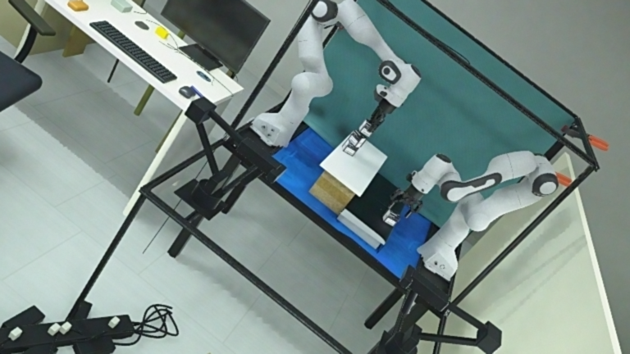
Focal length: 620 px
### Could you estimate how far the keyboard near <107, 34> is from the camera?
A: 4.66 m
B: 7.67 m
C: 2.82 m
D: 12.65 m
C

### Tell me which of the point at <25, 50> and the monitor near <225, 43> is more distant from the lens.
A: the point at <25, 50>
B: the monitor near <225, 43>
B

### I'd like to know how much farther the point at <176, 6> is than the point at <59, 324> from where the camera is.
A: 0.89 m
B: 0.61 m
C: 1.30 m
A

### Estimate the distance between the camera and the point at <531, 187>.
A: 1.74 m
B: 2.68 m
B

### what is distance of the point at <89, 321> to the camera
A: 2.45 m
B: 4.15 m
C: 7.04 m
A

### From this vantage point, how far off is the point at <300, 139>?
A: 1.51 m
B: 3.15 m
C: 6.57 m
B

